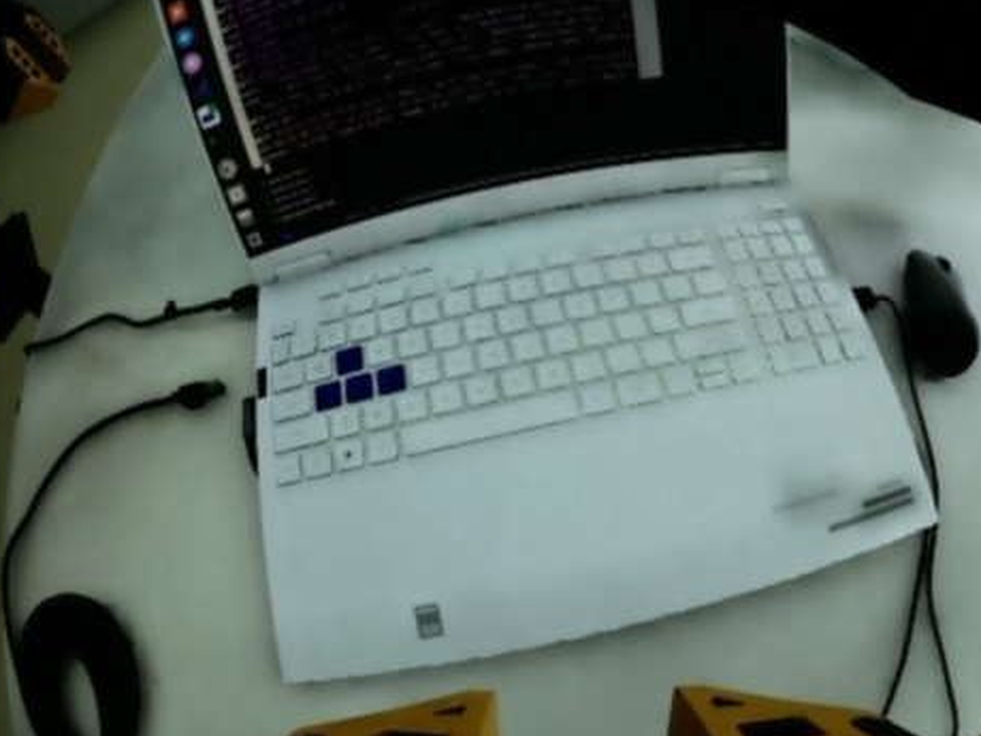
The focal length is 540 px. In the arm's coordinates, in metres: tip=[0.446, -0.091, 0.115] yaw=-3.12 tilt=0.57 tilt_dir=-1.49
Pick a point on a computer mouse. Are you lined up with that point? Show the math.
Computer mouse: at (952, 338)
Going straight down, the gripper lands at: (577, 648)
Gap right in the picture ~ 0.233 m
Gap up in the picture ~ 0.159 m
Picture right, in the arm's axes = (cos(yaw), sin(yaw)) = (cos(-3.12), sin(-3.12)) = (-1.000, -0.022)
Picture up, in the arm's axes = (-sin(yaw), cos(yaw)) = (0.022, -1.000)
Move = gap right * picture right + gap up * picture up = 0.233 * (-1.000, -0.022) + 0.159 * (0.022, -1.000) = (-0.230, -0.164) m
New position = tip + move = (0.446, -0.091) + (-0.230, -0.164) = (0.216, -0.255) m
Length of the move = sqrt((-0.230)**2 + (-0.164)**2) = 0.282 m
Lined up (within 0.02 m)? 0.282 >= 0.02, so no
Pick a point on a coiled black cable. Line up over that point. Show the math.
Coiled black cable: at (103, 664)
Going straight down, the gripper lands at: (577, 648)
Gap right in the picture ~ -0.284 m
Gap up in the picture ~ -0.041 m
Picture right, in the arm's axes = (cos(yaw), sin(yaw)) = (cos(-3.12), sin(-3.12)) = (-1.000, -0.022)
Picture up, in the arm's axes = (-sin(yaw), cos(yaw)) = (0.022, -1.000)
Move = gap right * picture right + gap up * picture up = -0.284 * (-1.000, -0.022) + (-0.041) * (0.022, -1.000) = (0.283, 0.047) m
New position = tip + move = (0.446, -0.091) + (0.283, 0.047) = (0.729, -0.044) m
Length of the move = sqrt(0.283**2 + 0.047**2) = 0.287 m
Lined up before moving (within 0.02 m)? 0.287 >= 0.02, so no
